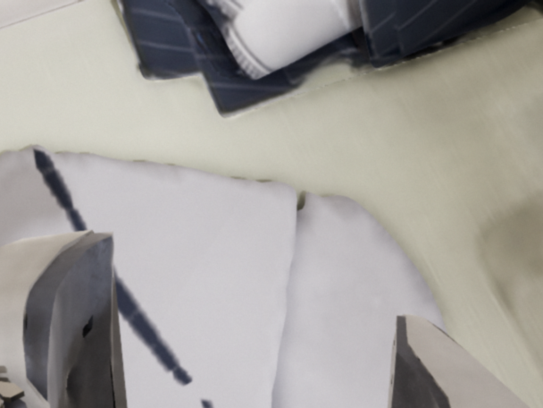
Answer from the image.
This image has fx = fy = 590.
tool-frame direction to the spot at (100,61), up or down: Up
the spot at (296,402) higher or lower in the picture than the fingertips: Lower
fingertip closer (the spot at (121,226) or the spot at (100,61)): The spot at (121,226)
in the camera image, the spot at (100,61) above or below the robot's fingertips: Above
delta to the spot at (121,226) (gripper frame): Left: 2.4 inches, down: 1.3 inches and forward: 5.3 inches
